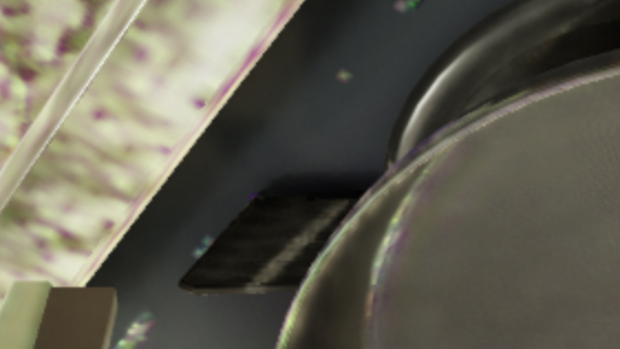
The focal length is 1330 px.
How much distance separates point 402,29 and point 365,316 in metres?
0.068

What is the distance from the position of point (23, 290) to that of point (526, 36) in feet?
0.597

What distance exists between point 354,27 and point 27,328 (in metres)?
0.179

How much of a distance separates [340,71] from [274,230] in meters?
0.043

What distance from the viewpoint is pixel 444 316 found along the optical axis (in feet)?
1.024

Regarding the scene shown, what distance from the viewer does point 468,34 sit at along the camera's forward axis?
12.26 inches

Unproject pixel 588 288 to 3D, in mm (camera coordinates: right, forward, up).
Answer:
(64, 306, -26)

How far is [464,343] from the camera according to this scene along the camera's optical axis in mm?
317

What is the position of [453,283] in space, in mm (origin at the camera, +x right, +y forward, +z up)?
(33, 306, -25)

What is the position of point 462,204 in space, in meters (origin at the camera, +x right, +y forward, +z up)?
(0.034, 0.293, -0.007)

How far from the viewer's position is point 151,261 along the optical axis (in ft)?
1.169

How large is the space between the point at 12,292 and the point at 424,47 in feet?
0.591

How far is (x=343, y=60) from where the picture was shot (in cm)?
31.9

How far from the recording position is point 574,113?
10.96 inches

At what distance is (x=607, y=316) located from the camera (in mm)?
311

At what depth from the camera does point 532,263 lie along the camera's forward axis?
30.2 cm

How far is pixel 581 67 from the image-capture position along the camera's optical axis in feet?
0.796

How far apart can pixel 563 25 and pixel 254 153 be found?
8.3cm
